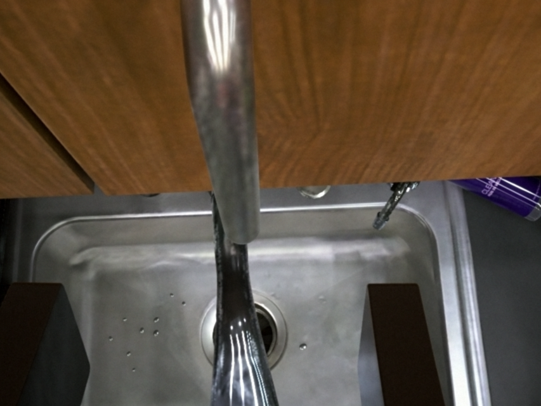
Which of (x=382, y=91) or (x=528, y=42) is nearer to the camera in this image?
(x=528, y=42)

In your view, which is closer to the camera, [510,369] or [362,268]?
[510,369]

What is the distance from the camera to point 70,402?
3.72 inches

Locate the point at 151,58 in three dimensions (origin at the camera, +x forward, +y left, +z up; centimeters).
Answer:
(13.9, 2.6, 3.2)

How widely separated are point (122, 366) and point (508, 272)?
500 millimetres

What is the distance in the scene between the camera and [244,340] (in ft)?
1.691

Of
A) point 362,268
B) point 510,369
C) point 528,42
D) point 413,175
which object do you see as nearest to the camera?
point 528,42

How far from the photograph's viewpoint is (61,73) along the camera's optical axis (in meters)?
0.143

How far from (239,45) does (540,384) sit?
71.7 cm

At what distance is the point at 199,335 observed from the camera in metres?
0.846

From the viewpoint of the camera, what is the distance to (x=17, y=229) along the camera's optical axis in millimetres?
747

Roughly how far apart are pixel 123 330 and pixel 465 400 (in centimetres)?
44.1

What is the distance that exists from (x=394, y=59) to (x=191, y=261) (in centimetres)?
74.7

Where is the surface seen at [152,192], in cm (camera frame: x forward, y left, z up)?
(22.8, 4.2, 0.4)

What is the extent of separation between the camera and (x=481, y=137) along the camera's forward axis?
192 mm

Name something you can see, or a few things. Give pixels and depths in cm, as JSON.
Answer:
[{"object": "faucet", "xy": [394, 202], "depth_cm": 51.4}]

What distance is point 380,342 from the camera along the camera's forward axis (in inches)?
3.21

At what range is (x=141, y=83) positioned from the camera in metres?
0.150
